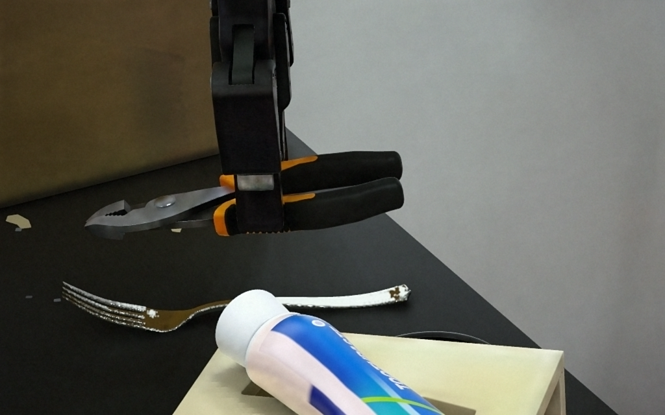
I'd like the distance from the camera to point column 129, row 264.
1.34 m
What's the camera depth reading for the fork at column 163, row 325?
1.27 m
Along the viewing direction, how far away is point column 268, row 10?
1.04 m
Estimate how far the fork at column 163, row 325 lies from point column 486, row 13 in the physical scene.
0.85 m
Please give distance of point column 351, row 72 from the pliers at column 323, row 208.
0.93 m
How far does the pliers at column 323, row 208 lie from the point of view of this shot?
1.10 m
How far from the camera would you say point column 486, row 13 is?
2.06 m
